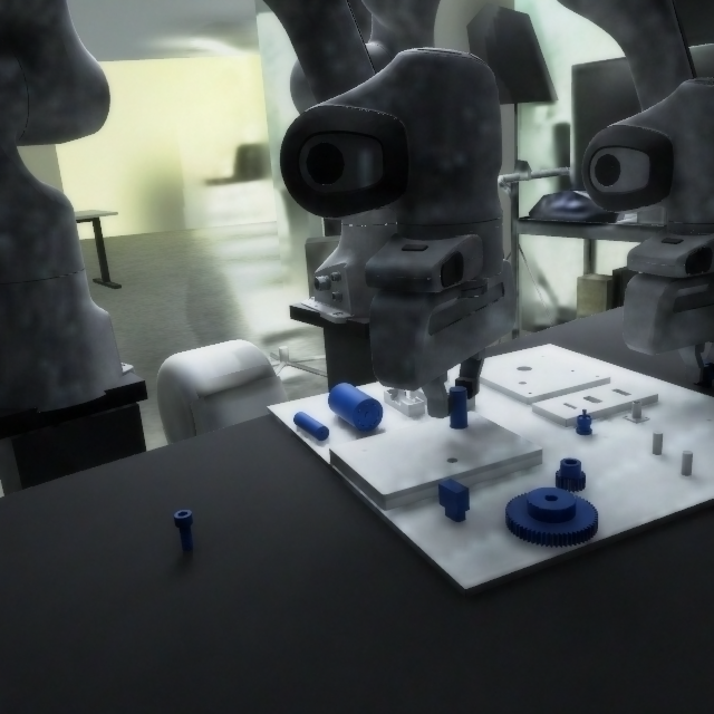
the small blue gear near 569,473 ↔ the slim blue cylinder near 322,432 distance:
232 millimetres
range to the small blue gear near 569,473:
548 millimetres
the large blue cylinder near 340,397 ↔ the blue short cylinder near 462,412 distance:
128 millimetres
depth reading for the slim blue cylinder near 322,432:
674 millimetres
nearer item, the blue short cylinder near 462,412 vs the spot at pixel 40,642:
The spot at pixel 40,642
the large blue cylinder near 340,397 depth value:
707 millimetres
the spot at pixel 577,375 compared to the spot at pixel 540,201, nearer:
The spot at pixel 577,375
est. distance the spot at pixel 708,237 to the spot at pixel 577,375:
192 millimetres
